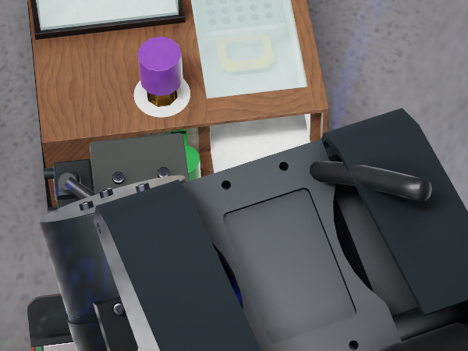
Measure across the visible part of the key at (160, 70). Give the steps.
Physical span: about 2.3 cm
Edge pixels: (138, 73), (182, 69)
Apparent span = sqrt((182 - 138)^2 + (73 - 69)^2) = 44 px
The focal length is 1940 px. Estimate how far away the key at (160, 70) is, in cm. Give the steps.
Depth = focal length * physical span / apparent span = 1940 * 2.3 / 44 = 101.4 cm
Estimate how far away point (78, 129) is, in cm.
101.8
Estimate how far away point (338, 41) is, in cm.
115.1
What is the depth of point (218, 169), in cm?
104.4
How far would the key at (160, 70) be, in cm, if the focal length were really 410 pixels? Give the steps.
Depth = focal length * physical span / apparent span = 410 * 2.3 / 44 = 21.4 cm
